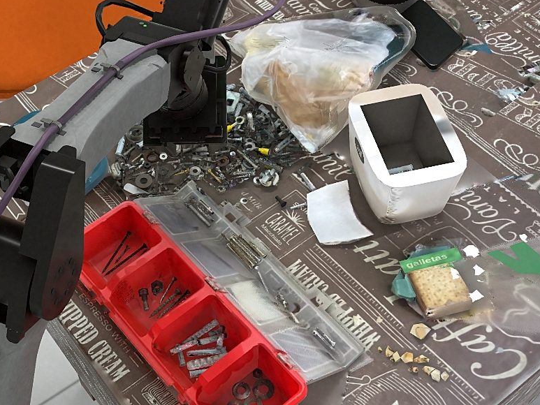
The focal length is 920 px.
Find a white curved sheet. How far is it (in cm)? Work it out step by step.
Pixel: (337, 225)
Edges: (312, 228), (353, 207)
Apparent size = sqrt((353 - 312)^2 + (228 - 207)^2) = 46 px
True size ≈ 5.8 cm
Depth = focal length * true size / apparent size = 920 * 5.8 / 46 = 116.0 cm
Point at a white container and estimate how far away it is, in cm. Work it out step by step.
Pixel: (377, 136)
Edges: (393, 86), (421, 219)
Apparent size = sqrt((421 - 393)^2 + (219 - 86)^2) = 136 px
True size ≈ 16.4 cm
Depth = focal length * true size / apparent size = 920 * 16.4 / 136 = 110.9 cm
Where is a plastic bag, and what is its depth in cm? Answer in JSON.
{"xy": [303, 88], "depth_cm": 115.9}
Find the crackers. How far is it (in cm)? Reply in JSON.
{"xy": [425, 276], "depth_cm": 104.0}
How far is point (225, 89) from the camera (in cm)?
101.9
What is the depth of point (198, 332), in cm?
102.8
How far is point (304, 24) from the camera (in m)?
1.254
